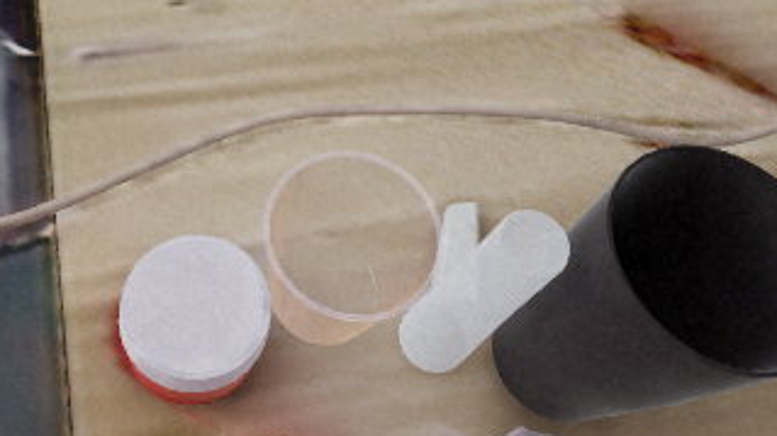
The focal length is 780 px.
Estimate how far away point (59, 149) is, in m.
0.41
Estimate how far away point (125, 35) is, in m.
0.45
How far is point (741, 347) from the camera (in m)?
0.30
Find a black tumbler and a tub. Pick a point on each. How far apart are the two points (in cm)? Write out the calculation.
Black tumbler: pixel (761, 276), depth ~ 30.6 cm
Tub: pixel (210, 342), depth ~ 32.0 cm
Gap in the image plane ~ 21.9 cm
Depth gap = 32.0 - 30.6 = 1.4 cm
Straight-line distance = sqrt(gap in the image plane**2 + depth gap**2) = sqrt(21.9**2 + 1.4**2) = 21.9 cm
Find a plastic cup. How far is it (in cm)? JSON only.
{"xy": [356, 208], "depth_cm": 37.5}
